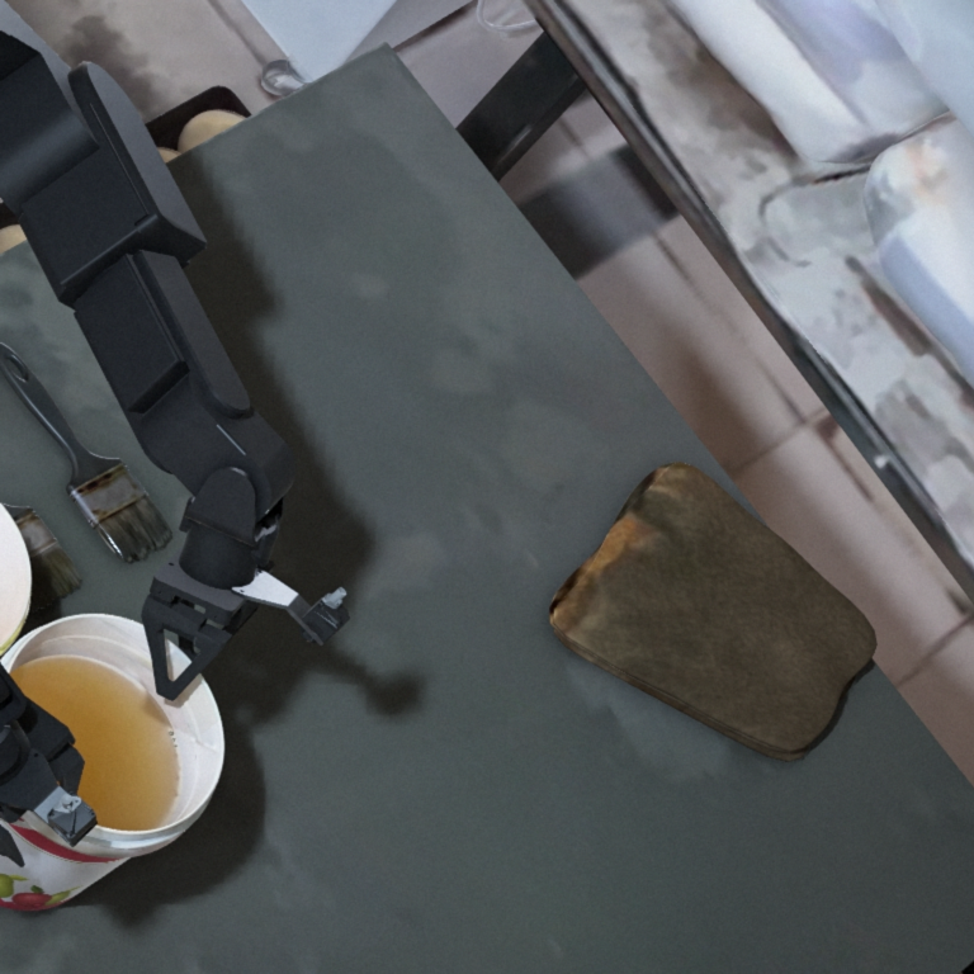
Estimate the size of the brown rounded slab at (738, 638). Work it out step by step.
Real size ≈ 25.4 cm
Edge pixels: (605, 537), (834, 710)
Size in pixels = √((834 - 605)² + (710 - 537)²) = 287 px
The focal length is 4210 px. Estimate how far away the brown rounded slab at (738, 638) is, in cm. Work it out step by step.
Depth = focal length · real size / size in pixels = 4210 · 25.4 / 287 = 372.6 cm
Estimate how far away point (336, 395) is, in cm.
358.5
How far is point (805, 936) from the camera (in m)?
3.574
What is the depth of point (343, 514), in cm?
352.9
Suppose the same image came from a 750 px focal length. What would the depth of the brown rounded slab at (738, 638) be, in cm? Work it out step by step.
Depth = focal length · real size / size in pixels = 750 · 25.4 / 287 = 66.4 cm
